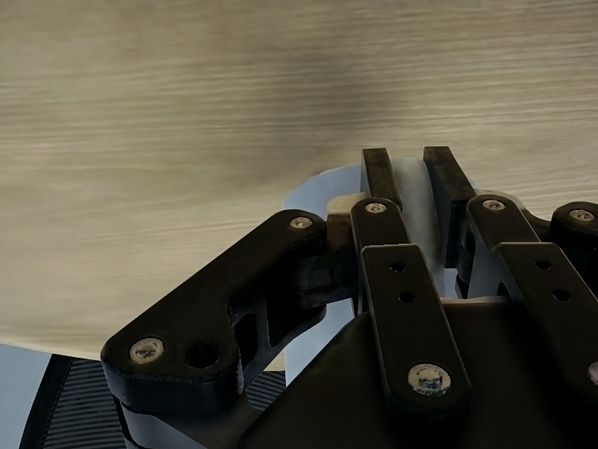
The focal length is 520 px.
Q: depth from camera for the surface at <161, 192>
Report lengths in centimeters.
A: 36.2
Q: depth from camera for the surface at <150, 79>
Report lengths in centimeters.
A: 28.0
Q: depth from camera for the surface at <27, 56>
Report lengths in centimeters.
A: 26.6
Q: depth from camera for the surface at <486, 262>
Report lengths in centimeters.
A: 11.1
